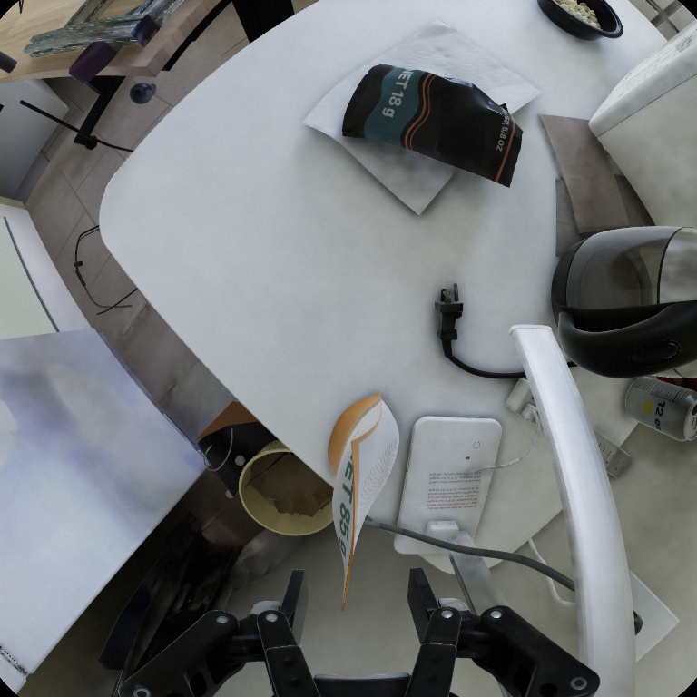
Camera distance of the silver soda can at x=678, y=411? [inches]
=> Roughly 10 inches from the viewpoint.
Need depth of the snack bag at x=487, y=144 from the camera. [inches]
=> Depth: 10 inches.
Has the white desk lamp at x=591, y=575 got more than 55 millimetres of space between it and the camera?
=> Yes.
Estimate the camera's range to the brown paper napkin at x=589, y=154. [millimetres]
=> Around 313 millimetres.
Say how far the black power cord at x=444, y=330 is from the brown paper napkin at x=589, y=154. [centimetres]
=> About 34 centimetres.
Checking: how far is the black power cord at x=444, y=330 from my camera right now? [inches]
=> About 13 inches from the camera.
